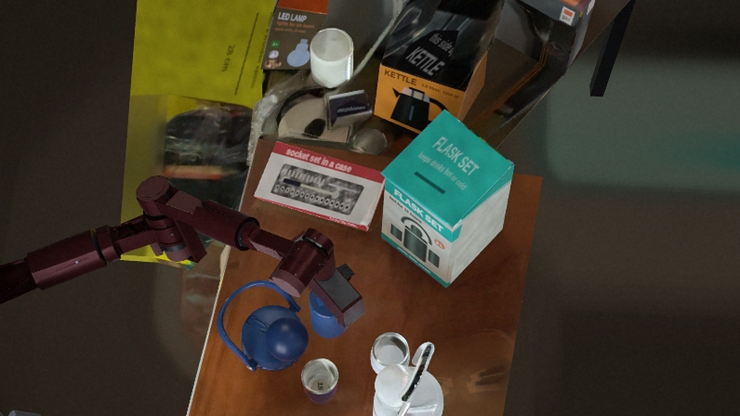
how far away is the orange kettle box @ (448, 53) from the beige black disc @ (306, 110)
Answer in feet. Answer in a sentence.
The actual distance between the beige black disc @ (306, 110) and the orange kettle box @ (448, 53) is close to 1.1 ft.
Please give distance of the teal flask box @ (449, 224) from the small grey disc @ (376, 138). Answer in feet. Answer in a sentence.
The actual distance between the teal flask box @ (449, 224) and the small grey disc @ (376, 138) is close to 1.5 ft.
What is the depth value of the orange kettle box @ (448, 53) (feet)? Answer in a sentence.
The distance from the camera to the orange kettle box @ (448, 53) comes out to 9.2 ft.
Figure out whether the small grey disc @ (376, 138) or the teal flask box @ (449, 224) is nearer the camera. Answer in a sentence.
In the depth comparison of the teal flask box @ (449, 224) and the small grey disc @ (376, 138), the closer one is the teal flask box.
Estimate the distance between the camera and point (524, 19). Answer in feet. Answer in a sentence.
The depth at point (524, 19) is 9.6 ft.
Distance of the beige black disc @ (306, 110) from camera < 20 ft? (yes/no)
yes
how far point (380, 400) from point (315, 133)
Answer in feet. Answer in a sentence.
Point (380, 400) and point (315, 133) sit about 2.3 ft from each other.
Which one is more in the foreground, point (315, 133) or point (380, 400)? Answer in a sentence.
Between point (315, 133) and point (380, 400), the one closer to the camera is point (380, 400).
